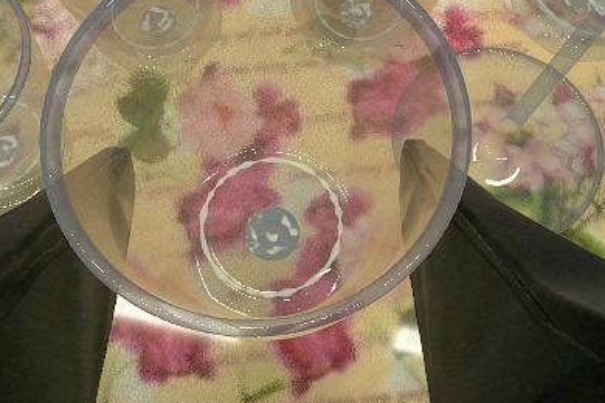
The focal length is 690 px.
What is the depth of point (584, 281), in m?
0.08
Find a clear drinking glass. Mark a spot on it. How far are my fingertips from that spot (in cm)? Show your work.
Where the fingertips would meet: at (265, 131), depth ≈ 14.1 cm
Clear drinking glass: at (272, 90), depth ≈ 14.8 cm
Forward = object depth − fingertip depth = 14.8 − 14.1 = 0.7 cm
Right of the fingertips ≈ 0.1 cm
Down from the fingertips ≈ -0.9 cm
Distance = √(forward² + right² + down²) = √(0.7² + 0.1² + (-0.9)²) = 1.1 cm
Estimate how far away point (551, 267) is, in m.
0.08
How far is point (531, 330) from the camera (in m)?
0.07
